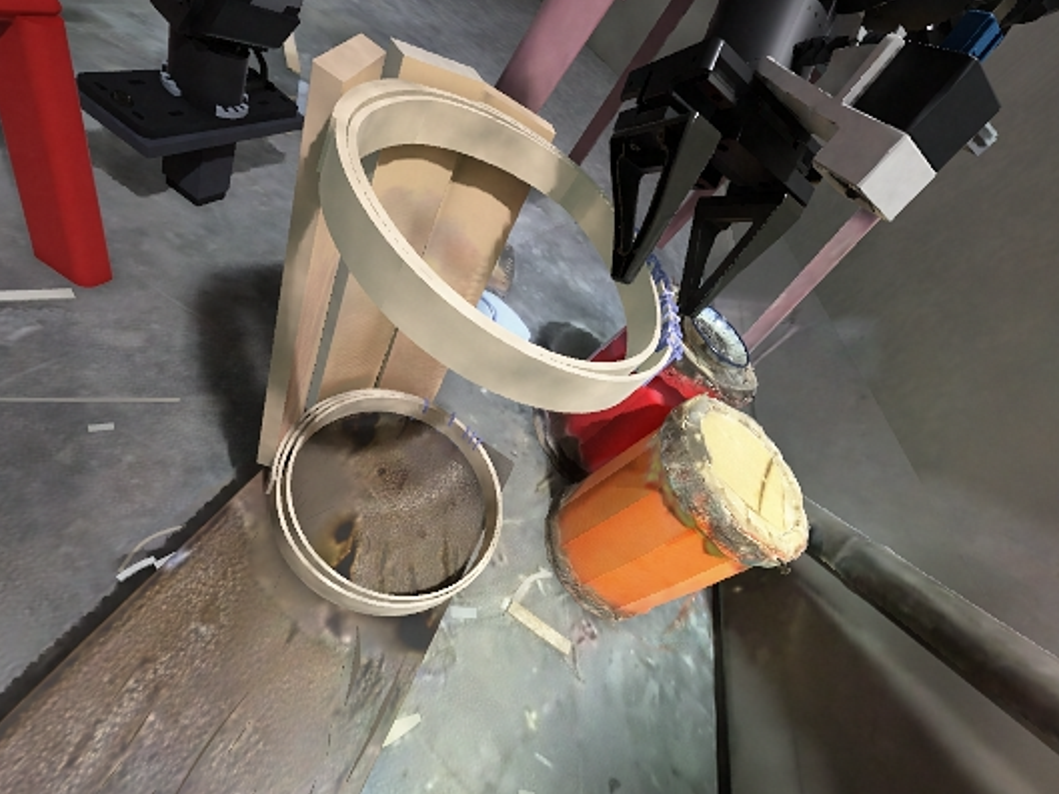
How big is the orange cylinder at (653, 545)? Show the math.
Real span: about 28.6 cm
Edge pixels: (575, 601), (780, 455)
Apparent span = sqrt((780 - 575)^2 + (601 - 455)^2) = 252 px
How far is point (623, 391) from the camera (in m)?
0.191
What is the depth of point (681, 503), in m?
0.430
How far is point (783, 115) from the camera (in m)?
0.221
